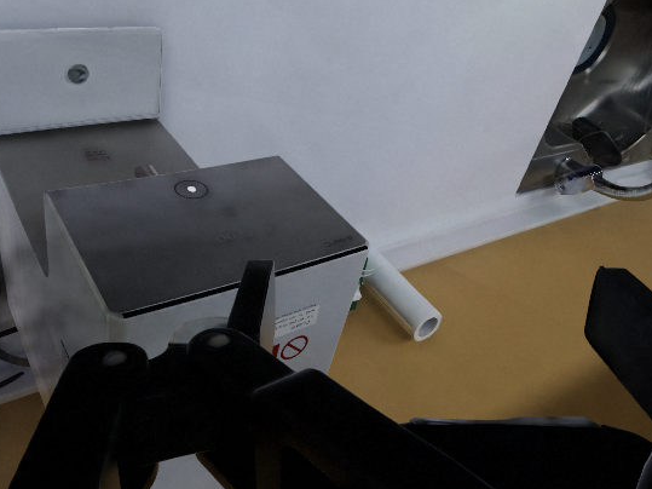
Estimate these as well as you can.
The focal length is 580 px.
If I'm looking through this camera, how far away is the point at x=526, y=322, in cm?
109.2 centimetres.
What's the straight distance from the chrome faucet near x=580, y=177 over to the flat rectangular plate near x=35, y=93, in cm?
112.0 centimetres.
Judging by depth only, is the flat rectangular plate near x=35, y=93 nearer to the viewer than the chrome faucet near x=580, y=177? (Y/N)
Y.
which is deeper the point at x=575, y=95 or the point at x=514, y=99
The point at x=575, y=95.
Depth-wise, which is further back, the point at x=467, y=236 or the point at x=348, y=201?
The point at x=467, y=236.
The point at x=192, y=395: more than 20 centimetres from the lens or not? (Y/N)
N.
